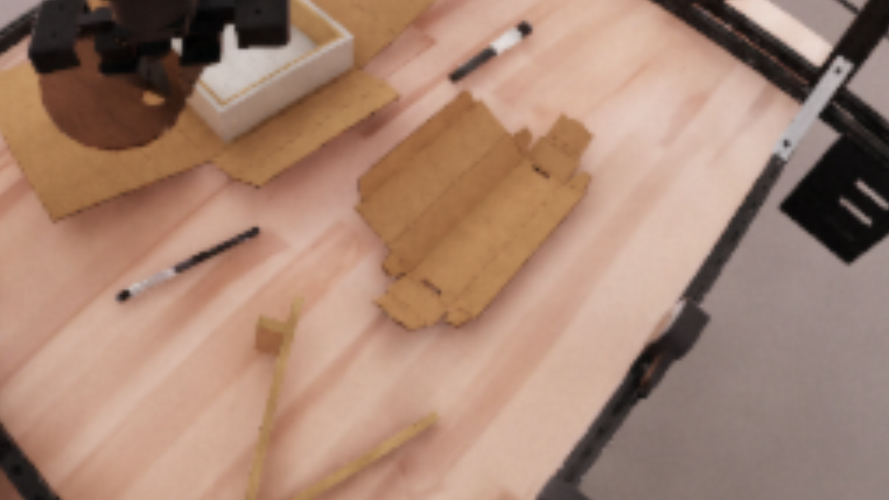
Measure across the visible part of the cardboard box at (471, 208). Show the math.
Actual size ≈ 14.7 cm
Endpoints: (397, 143), (528, 258)
Apparent size = sqrt((528 - 397)^2 + (258 - 143)^2) = 174 px
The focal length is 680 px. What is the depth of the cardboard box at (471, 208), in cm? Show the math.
Distance = focal length * actual size / apparent size = 680 * 14.7 / 174 = 57.4 cm
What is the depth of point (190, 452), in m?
0.443
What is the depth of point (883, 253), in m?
1.876
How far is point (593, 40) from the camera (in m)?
0.753
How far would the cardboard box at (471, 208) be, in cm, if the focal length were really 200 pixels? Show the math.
Distance = focal length * actual size / apparent size = 200 * 14.7 / 174 = 16.9 cm
